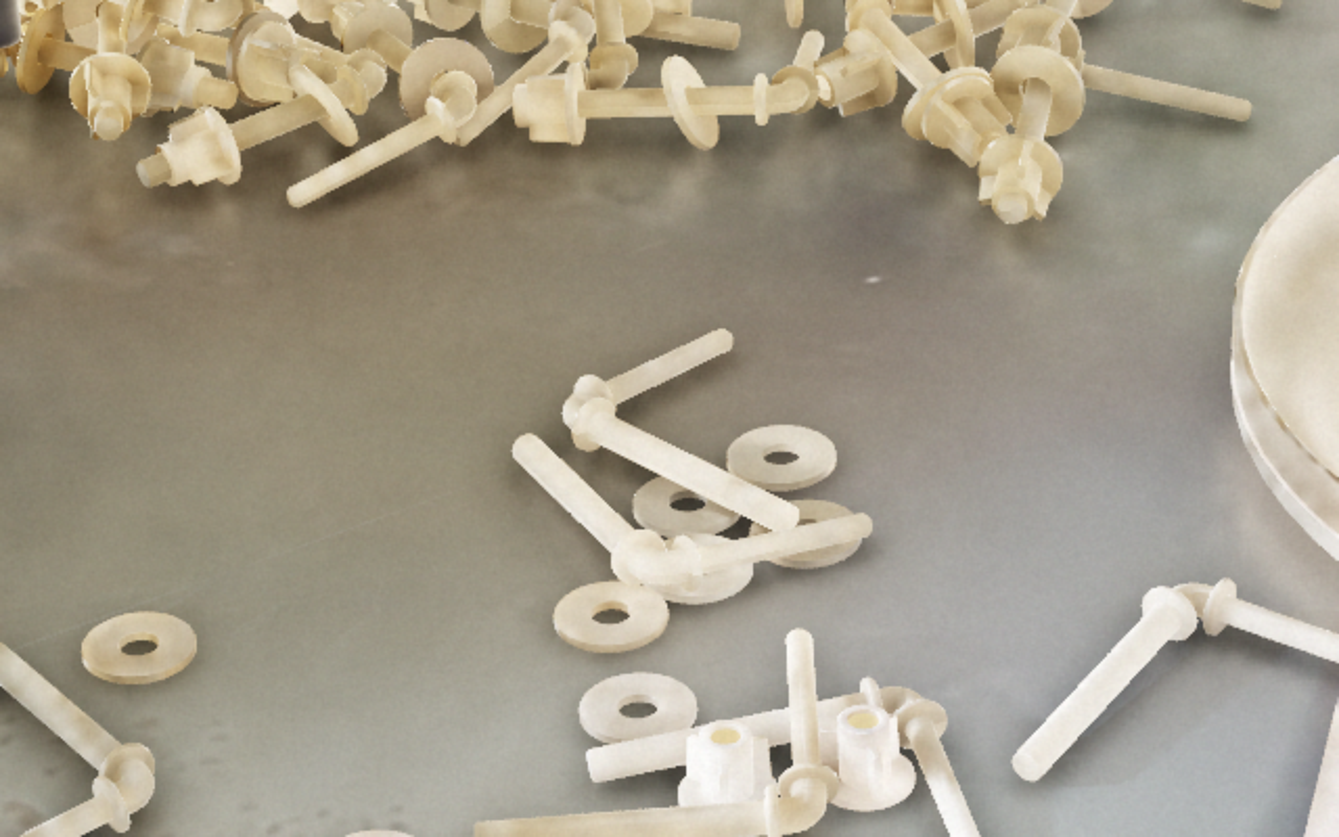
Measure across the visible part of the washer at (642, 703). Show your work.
True size ≈ 2.9 cm
Endpoints: (579, 717), (692, 693)
Size in the image = √((692 - 579)² + (717 - 693)²) = 116 px
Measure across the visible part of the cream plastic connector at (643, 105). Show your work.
True size ≈ 8.9 cm
Endpoints: (514, 123), (817, 83)
Size in the image = √((817 - 514)² + (123 - 83)²) = 306 px
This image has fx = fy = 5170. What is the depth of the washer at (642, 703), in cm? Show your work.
Depth = focal length · true size / size in the image = 5170 · 2.9 / 116 = 129.2 cm
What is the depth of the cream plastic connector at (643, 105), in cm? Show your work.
Depth = focal length · true size / size in the image = 5170 · 8.9 / 306 = 150.4 cm
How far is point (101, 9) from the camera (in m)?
1.545
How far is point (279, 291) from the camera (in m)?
1.448
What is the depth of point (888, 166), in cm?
149.4
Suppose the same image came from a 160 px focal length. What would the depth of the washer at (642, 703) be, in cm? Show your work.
Depth = focal length · true size / size in the image = 160 · 2.9 / 116 = 4.0 cm
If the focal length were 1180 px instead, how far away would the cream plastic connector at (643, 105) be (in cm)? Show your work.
Depth = focal length · true size / size in the image = 1180 · 8.9 / 306 = 34.3 cm
